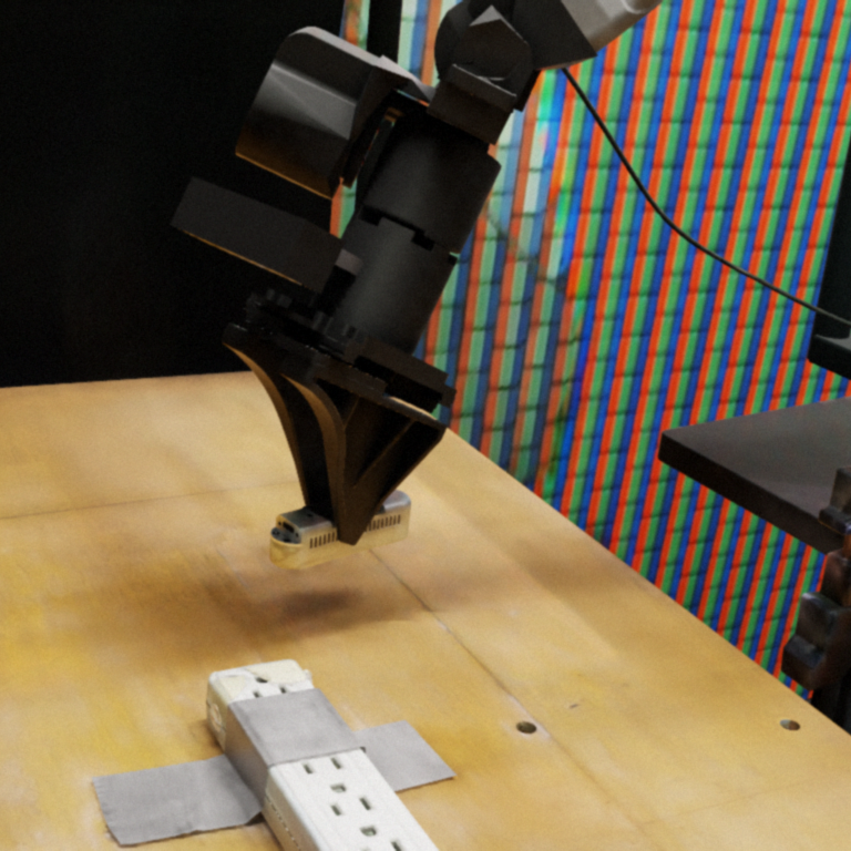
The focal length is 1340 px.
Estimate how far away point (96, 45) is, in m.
0.985
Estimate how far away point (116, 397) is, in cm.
100.5
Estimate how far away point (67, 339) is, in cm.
105.3
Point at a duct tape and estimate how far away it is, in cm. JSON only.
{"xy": [208, 792], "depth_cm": 56.8}
